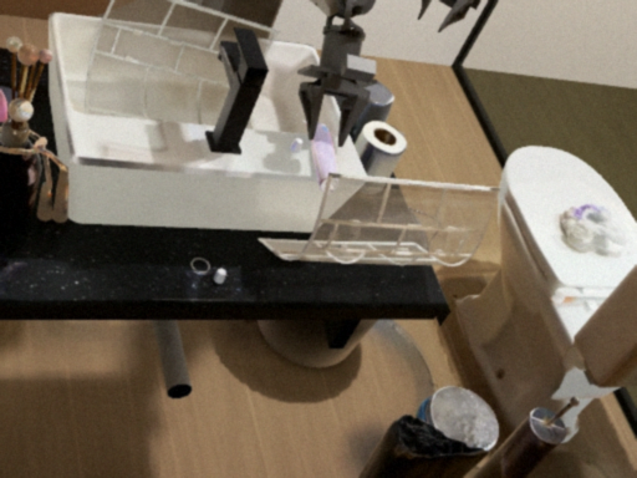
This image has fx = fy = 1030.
- the spot at pixel (3, 445) depth: 204 cm
- farther target (the dark brown cylinder near (540, 438), the mesh filter near (401, 232)): the dark brown cylinder
- distance between the reed diffuser bottle near (16, 210) and the black tap near (245, 101): 33 cm
- distance from the tap lever near (250, 72) to the dark brown cylinder near (540, 438): 117 cm
